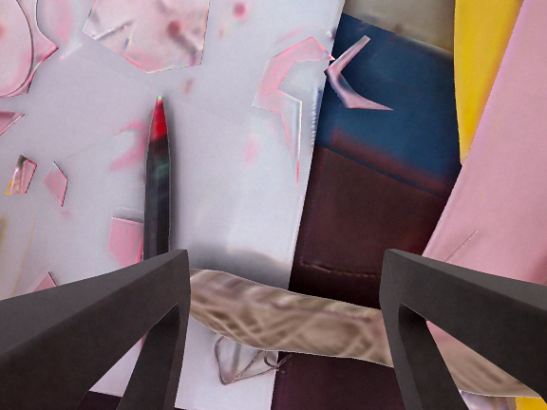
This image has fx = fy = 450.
So how far away from us is pixel <348, 385> in this picture? -> around 217 mm
Please tell me the depth of the pink offcut located at <339, 86> as seen from the camera. -> around 211 mm
what is distance of pixel <65, 130> to the camera -> around 213 mm
Depth of the yellow paper sheets located at <479, 38> from the viewer? -> around 188 mm
What's the as-the-crow-flies distance from the pink offcut located at <339, 86> to the yellow paper sheets located at <479, 38>? -> around 60 mm
Can you tell how far pixel <276, 217> is from the camera? -> around 214 mm
camera to pixel <319, 142> distance pls -> around 223 mm
Distance of pixel <297, 278> from the lens? -> around 216 mm
